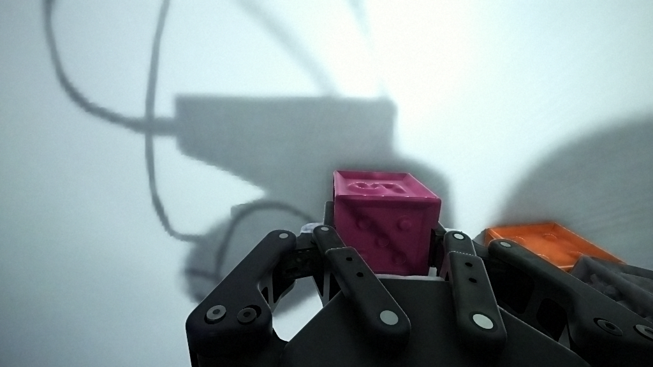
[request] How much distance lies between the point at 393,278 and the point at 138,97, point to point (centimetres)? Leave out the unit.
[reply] 19.6
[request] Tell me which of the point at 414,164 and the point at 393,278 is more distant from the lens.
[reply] point at 414,164
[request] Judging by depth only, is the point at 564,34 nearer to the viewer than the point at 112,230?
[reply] yes
